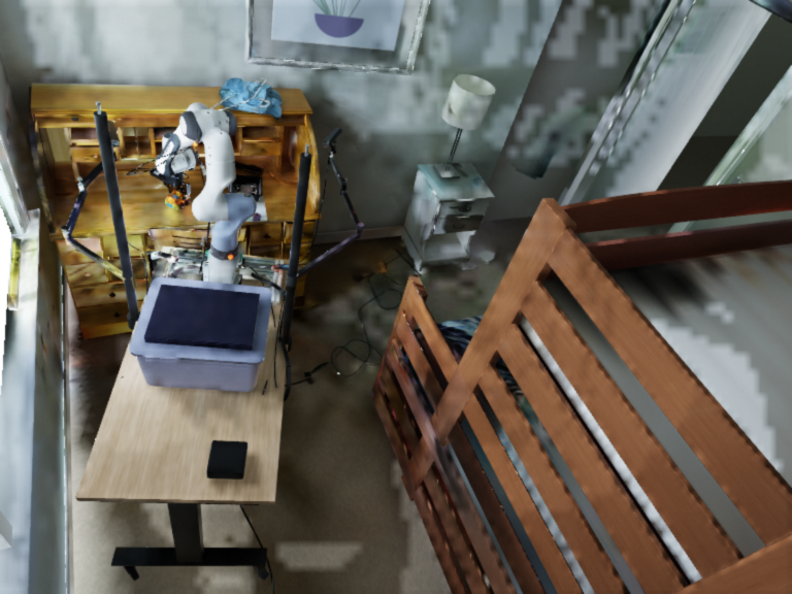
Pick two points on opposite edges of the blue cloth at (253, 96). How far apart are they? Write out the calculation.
True size ≈ 30.7 cm
Edge pixels: (219, 91), (282, 101)
Size in pixels = sqrt((282 - 219)^2 + (101 - 91)^2) = 64 px
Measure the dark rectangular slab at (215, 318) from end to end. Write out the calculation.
True size ≈ 35.9 cm
Edge pixels: (151, 313), (255, 322)
Size in pixels = sqrt((255 - 151)^2 + (322 - 313)^2) = 104 px
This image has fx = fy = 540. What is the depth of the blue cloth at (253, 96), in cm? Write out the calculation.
Distance from the camera = focal length * true size / size in pixels = 540 * 30.7 / 64 = 259.0 cm
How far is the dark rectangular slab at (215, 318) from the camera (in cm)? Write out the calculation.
Distance from the camera = focal length * true size / size in pixels = 540 * 35.9 / 104 = 186.4 cm
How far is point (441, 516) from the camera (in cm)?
243.3
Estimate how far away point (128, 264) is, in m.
2.000
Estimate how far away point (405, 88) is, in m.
3.246
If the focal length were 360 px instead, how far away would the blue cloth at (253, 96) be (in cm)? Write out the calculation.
Distance from the camera = focal length * true size / size in pixels = 360 * 30.7 / 64 = 172.7 cm
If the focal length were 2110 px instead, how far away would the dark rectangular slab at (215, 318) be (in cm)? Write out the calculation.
Distance from the camera = focal length * true size / size in pixels = 2110 * 35.9 / 104 = 728.4 cm
